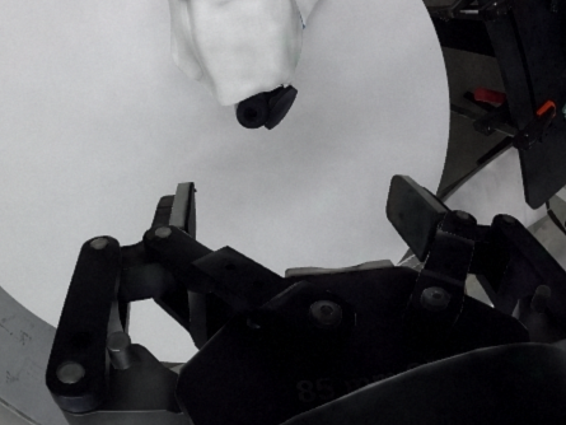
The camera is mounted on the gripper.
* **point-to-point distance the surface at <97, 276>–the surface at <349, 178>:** 0.54 metres.
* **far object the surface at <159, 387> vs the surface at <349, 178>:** The surface at <349, 178>.
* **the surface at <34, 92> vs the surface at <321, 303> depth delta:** 0.37 metres.
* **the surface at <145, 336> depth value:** 0.71 metres.
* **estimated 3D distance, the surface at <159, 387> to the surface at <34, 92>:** 0.53 metres.
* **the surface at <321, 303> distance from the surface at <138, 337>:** 0.73 metres.
